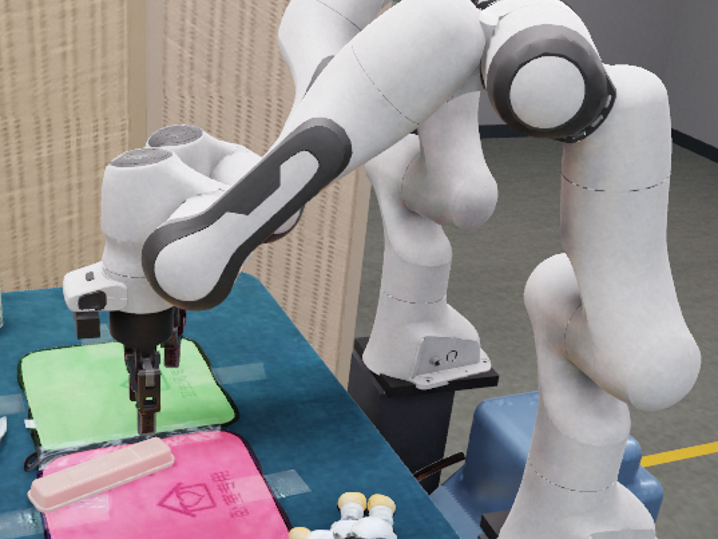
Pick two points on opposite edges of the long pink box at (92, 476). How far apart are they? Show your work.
True span ≈ 19.6 cm
Opposite edges: (30, 500), (169, 448)
Apparent span = √((169 - 30)² + (500 - 448)²) = 148 px
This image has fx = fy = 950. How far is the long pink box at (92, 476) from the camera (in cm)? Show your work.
Distance from the camera = focal length · true span / apparent span = 950 · 19.6 / 148 = 125.8 cm
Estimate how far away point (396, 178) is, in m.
1.49
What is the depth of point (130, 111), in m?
2.03
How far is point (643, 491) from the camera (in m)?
1.50
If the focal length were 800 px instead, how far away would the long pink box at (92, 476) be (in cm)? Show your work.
Distance from the camera = focal length · true span / apparent span = 800 · 19.6 / 148 = 105.9 cm
